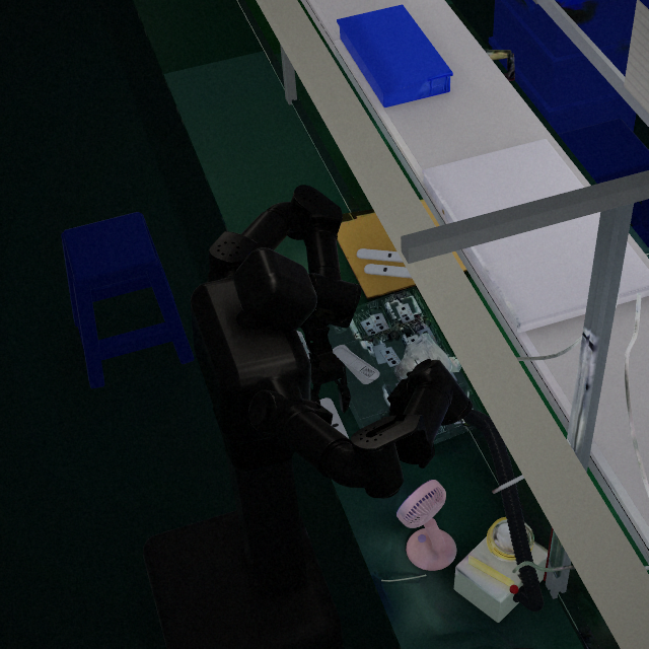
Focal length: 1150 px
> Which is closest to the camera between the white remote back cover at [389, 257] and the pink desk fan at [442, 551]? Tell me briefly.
The pink desk fan.
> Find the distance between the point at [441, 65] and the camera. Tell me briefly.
Approximately 2.94 metres.
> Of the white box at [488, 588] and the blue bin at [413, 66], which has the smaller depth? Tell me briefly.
The white box, it seems.
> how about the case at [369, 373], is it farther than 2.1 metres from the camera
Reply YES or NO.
YES
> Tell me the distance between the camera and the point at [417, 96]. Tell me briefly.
2.94 metres, roughly.
